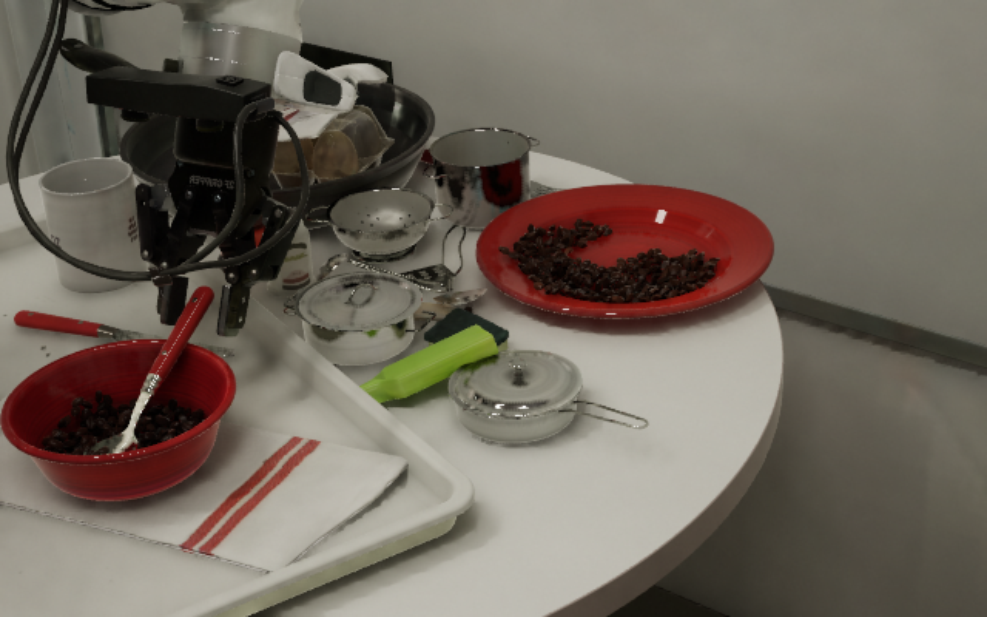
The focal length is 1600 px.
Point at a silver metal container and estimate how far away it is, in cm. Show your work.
Position in the image: (464, 178)
Edges: (426, 168), (530, 185)
Apparent size = √((530 − 426)² + (185 − 168)²) = 105 px
Actual size ≈ 9.8 cm
Depth = focal length × actual size / apparent size = 1600 × 9.8 / 105 = 149.3 cm
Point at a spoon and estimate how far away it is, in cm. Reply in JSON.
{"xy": [192, 307], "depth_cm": 120.0}
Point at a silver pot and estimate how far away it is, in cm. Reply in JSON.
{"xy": [392, 338], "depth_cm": 128.3}
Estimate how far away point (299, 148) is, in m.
1.15
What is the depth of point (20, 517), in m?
1.11
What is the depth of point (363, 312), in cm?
127.8
